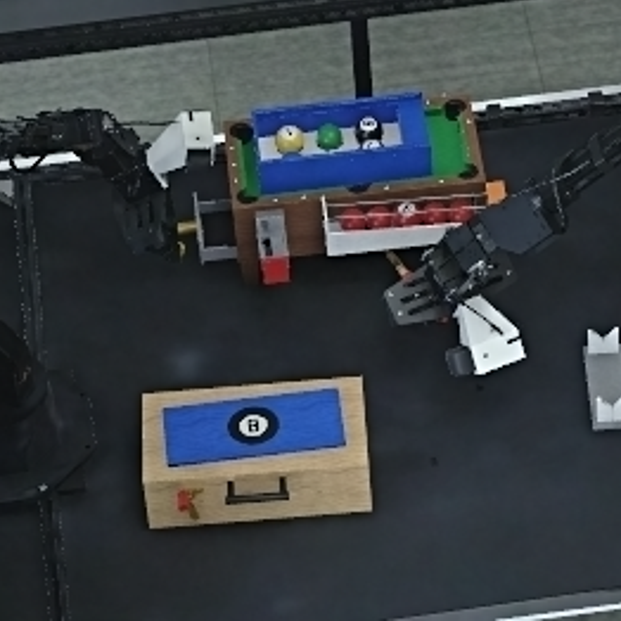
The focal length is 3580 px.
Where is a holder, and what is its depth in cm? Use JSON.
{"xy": [615, 380], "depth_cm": 400.4}
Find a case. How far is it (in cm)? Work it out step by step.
Position in the image: (328, 477)
Endpoints: (142, 461), (367, 443)
Size in the image = √((367 - 142)² + (461 - 443)²) = 226 px
Actual size ≈ 24.3 cm
Depth = focal length · actual size / size in the image = 3580 · 24.3 / 226 = 384.9 cm
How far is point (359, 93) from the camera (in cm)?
426.7
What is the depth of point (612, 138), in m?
3.793
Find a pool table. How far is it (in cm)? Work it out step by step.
Position in the image: (233, 233)
Endpoints: (194, 209), (483, 172)
Size in the image = √((483 - 194)² + (209 - 172)²) = 291 px
Actual size ≈ 34.7 cm
Depth = focal length · actual size / size in the image = 3580 · 34.7 / 291 = 426.9 cm
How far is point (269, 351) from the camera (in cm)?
407.1
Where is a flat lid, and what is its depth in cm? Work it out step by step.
Position in the image: (242, 415)
Endpoints: (164, 438), (341, 416)
Size in the image = √((341 - 164)² + (438 - 416)²) = 178 px
Actual size ≈ 19.3 cm
Depth = focal length · actual size / size in the image = 3580 · 19.3 / 178 = 388.2 cm
